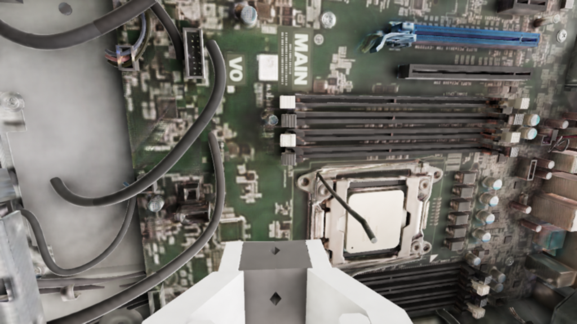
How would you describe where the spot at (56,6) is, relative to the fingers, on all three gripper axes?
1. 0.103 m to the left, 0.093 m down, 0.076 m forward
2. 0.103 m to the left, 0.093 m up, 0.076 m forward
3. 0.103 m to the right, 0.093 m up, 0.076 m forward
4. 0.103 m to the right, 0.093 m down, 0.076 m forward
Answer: 2. 0.103 m to the left, 0.093 m up, 0.076 m forward
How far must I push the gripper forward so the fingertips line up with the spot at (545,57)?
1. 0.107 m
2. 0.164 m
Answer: 1. 0.107 m
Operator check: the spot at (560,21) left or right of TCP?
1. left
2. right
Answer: 2. right
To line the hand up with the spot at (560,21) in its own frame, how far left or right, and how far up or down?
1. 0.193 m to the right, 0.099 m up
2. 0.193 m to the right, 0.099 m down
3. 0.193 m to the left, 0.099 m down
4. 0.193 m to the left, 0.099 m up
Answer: 1. 0.193 m to the right, 0.099 m up
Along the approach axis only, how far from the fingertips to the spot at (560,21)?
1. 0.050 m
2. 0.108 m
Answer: 2. 0.108 m
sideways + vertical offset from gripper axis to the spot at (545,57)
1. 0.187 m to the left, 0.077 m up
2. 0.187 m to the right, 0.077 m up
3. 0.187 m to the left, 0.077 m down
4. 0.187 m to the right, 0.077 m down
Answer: 2. 0.187 m to the right, 0.077 m up
